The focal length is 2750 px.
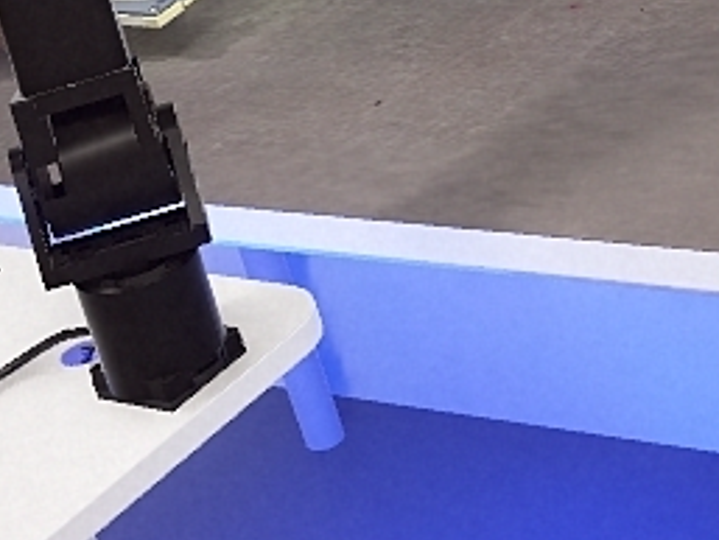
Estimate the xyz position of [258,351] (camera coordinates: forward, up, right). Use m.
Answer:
(1.310, -0.039, -0.048)

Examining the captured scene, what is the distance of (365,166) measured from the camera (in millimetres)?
1453

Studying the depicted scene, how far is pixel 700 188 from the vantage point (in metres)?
1.318

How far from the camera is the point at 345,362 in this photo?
2791 millimetres

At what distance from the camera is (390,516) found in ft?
8.508

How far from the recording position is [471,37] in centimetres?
156.7

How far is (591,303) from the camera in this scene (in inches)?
99.38

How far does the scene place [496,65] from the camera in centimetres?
152.1

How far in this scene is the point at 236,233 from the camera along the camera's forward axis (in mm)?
1469

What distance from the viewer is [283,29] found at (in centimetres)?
166.3
